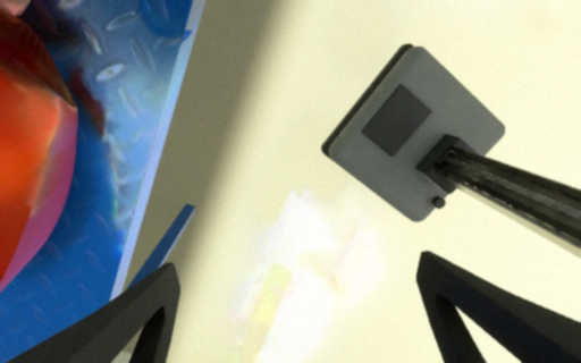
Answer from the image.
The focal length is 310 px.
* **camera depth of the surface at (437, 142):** 1.09 metres.
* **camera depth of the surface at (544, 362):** 0.06 metres.
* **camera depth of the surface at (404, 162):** 1.10 metres.
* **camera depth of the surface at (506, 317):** 0.07 metres.
